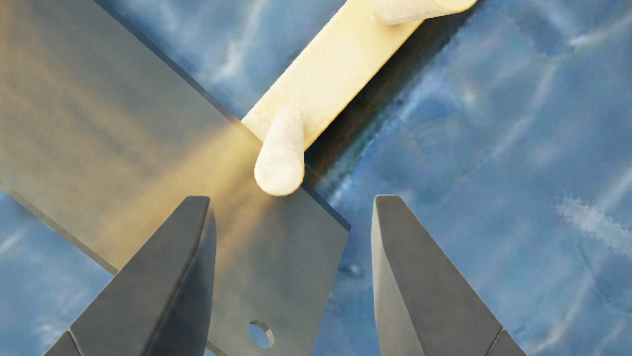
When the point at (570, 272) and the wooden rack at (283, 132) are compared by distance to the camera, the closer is the wooden rack at (283, 132).
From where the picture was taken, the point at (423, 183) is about 22.7 centimetres away.
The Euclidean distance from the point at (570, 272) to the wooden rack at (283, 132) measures 14.2 centimetres.
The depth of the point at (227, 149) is 19.0 centimetres.
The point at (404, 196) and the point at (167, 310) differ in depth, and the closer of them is the point at (167, 310).
